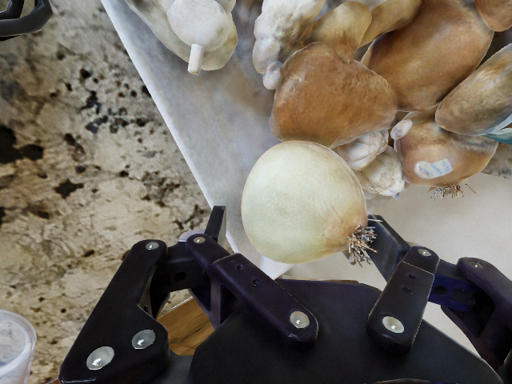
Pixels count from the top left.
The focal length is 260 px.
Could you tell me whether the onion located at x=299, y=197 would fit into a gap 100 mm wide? yes
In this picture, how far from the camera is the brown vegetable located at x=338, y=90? 160 mm
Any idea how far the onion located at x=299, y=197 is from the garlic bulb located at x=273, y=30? 96 mm
